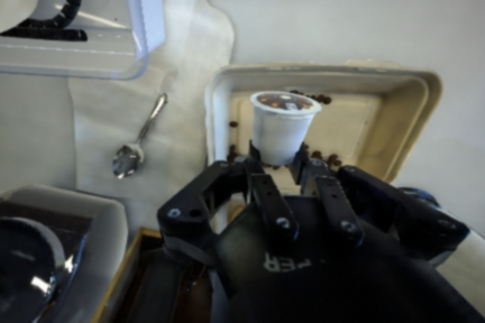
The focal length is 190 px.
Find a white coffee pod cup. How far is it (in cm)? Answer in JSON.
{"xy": [274, 109], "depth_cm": 12.0}
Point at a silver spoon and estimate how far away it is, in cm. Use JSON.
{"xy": [121, 168], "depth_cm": 27.5}
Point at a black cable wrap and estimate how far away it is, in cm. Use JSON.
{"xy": [63, 34], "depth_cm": 18.3}
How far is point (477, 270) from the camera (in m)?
0.194
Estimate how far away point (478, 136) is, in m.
0.257
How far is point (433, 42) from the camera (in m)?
0.204
